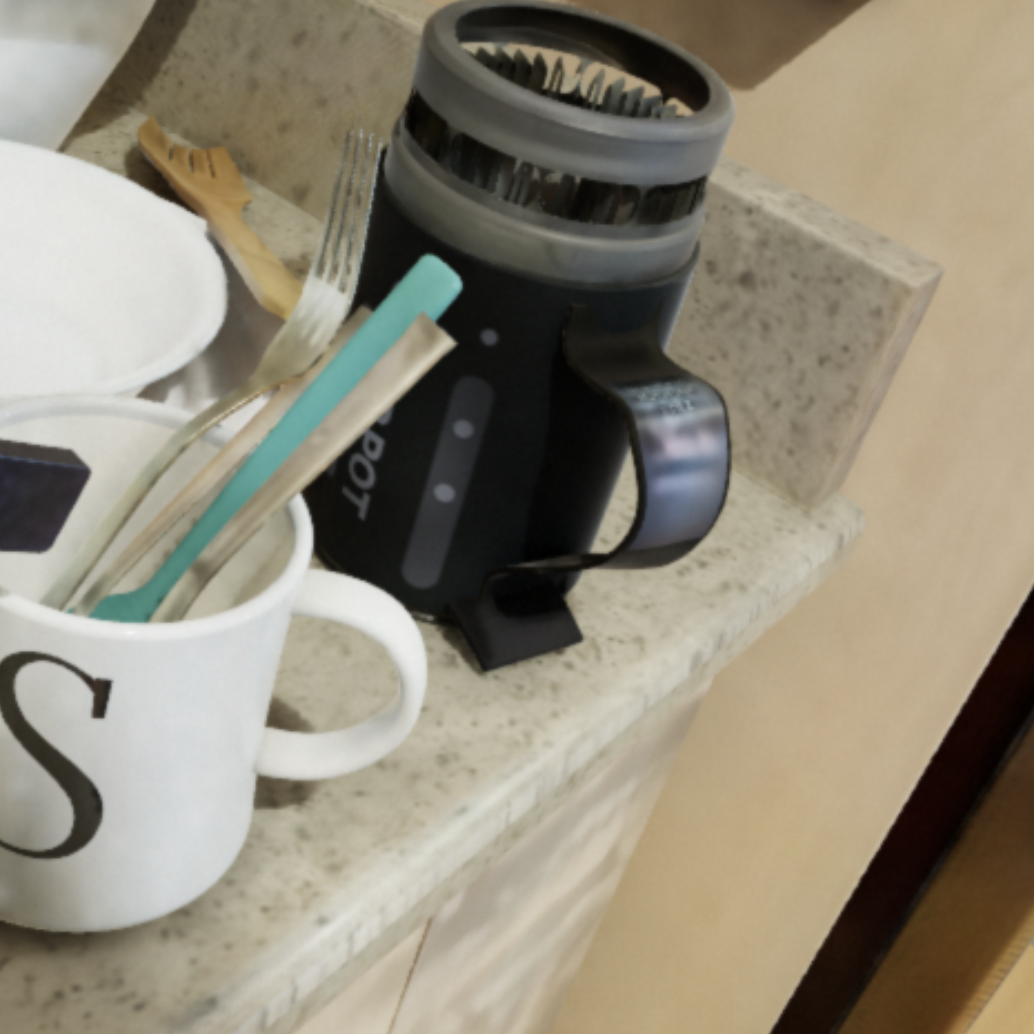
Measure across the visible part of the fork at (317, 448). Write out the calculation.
Physical size: about 9.7 cm
Edge pixels: (155, 611), (439, 327)
Apparent size = sqrt((439 - 155)^2 + (611 - 327)^2) = 402 px
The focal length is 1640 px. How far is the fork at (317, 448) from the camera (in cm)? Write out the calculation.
Depth = focal length * physical size / apparent size = 1640 * 9.7 / 402 = 39.6 cm
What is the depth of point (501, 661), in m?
0.523
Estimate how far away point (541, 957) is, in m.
0.773
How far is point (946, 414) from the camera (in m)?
0.624
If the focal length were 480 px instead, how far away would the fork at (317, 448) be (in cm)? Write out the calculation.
Depth = focal length * physical size / apparent size = 480 * 9.7 / 402 = 11.6 cm
